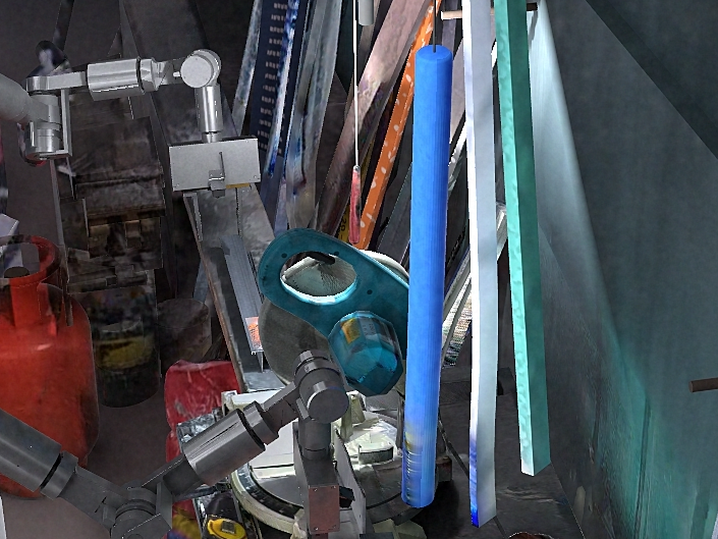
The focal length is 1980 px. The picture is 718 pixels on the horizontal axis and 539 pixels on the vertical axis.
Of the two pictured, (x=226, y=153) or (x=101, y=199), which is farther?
(x=101, y=199)

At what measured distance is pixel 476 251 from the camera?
2.481 m

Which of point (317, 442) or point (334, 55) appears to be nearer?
point (317, 442)

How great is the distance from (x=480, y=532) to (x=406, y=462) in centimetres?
59.1

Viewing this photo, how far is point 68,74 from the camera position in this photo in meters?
3.623

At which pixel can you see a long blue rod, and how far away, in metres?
(425, 104), 2.344 metres

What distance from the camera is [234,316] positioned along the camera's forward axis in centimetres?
368.8

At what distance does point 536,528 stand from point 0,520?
0.873 meters

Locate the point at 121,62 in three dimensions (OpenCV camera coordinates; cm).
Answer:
(-43.3, -37.7, 360.5)

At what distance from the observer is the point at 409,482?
8.816ft

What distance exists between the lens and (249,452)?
2.727 metres

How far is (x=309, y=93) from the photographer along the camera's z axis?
4.463 m

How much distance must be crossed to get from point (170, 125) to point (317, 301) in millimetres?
1457

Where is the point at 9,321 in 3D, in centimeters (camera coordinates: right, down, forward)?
(-77.3, 11.5, 437.9)

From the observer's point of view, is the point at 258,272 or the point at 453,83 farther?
the point at 453,83

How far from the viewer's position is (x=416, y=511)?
3.197 metres

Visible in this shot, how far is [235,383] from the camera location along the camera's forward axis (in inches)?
154.91

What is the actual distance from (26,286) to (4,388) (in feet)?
0.786
